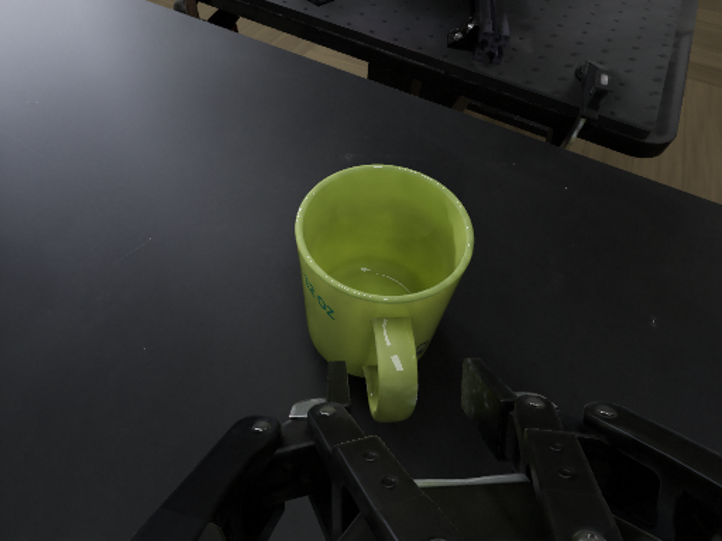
Question: how much deeper in the frame is the yellow green mug at (350, 258) than the spot at pixel (349, 514)
Answer in mm. Spell it out.
Answer: one hundred eighty-six millimetres

Question: Quick one: depth of the spot at pixel (219, 64) (mm)? Spell it out.
Answer: four hundred forty millimetres

Question: please estimate depth for the spot at pixel (392, 133)
Answer in mm. Spell it out.
Answer: three hundred eighty-nine millimetres

